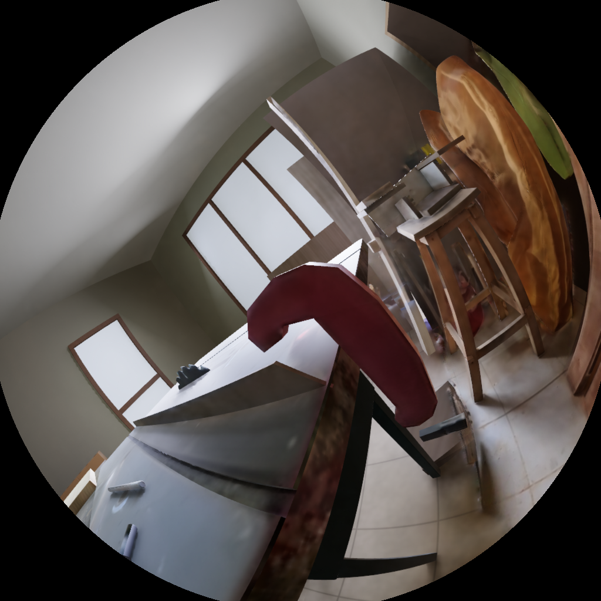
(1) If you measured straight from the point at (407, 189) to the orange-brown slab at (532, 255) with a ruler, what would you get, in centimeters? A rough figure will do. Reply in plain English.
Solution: Estimated: 62 centimetres.
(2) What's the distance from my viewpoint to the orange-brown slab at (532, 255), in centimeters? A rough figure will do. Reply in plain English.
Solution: Its depth is about 48 centimetres.
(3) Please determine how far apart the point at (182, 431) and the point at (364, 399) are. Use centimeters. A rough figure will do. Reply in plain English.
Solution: They're about 34 centimetres apart.
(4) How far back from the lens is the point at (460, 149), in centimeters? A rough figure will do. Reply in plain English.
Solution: 64 centimetres or so.
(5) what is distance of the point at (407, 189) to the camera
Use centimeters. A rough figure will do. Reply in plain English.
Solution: That's 78 centimetres.
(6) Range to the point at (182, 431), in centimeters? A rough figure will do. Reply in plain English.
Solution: That's 13 centimetres.
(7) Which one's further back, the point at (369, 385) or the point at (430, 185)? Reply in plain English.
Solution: The point at (430, 185) is the farther one.
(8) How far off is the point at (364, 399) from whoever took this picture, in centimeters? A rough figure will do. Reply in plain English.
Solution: The camera is 38 centimetres from the point at (364, 399).
